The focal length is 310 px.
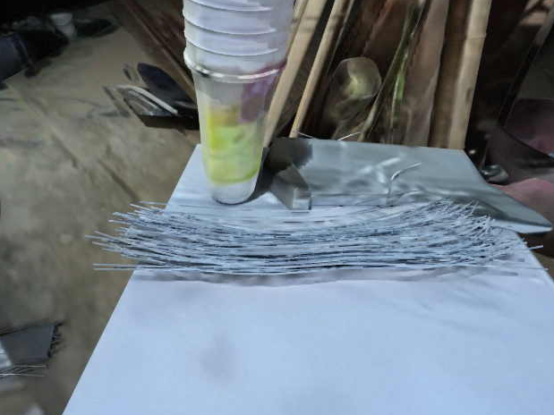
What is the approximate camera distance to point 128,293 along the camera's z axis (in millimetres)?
252

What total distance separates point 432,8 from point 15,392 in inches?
40.58

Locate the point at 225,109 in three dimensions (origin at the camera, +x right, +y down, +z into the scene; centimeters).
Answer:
(-4.1, -7.8, 24.3)

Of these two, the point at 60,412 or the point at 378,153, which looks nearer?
the point at 378,153

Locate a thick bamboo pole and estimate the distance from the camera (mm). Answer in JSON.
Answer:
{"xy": [456, 96], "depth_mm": 644}

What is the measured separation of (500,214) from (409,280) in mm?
134

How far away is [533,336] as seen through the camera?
25.3 centimetres

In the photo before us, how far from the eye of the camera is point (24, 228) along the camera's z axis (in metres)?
0.73

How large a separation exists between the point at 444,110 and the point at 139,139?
94.0 centimetres

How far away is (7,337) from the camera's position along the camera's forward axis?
520 millimetres

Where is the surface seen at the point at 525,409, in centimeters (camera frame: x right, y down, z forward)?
(16.1, 13.1, 21.3)

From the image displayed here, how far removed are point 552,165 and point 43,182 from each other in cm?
130.2

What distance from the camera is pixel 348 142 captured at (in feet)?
1.38

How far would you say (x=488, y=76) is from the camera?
27.72 inches

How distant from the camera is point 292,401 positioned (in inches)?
8.02

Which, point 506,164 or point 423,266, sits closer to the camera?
point 423,266

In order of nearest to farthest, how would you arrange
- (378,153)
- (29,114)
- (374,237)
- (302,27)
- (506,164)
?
(374,237) → (378,153) → (302,27) → (506,164) → (29,114)

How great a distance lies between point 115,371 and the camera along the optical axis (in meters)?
0.21
